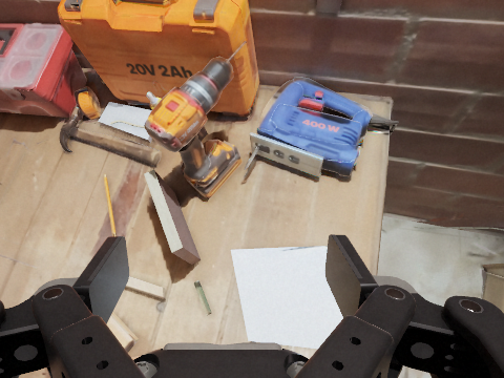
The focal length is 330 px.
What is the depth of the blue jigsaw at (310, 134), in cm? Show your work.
Real span ≈ 19.3 cm
Edges: (260, 118), (359, 150)
Span in the image = √((359 - 260)² + (150 - 118)²) = 104 px
Distance = focal length · real span / span in the image = 330 · 19.3 / 104 = 61.2 cm
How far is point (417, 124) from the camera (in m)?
0.73
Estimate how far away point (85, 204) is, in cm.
69.9
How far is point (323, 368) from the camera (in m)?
0.07
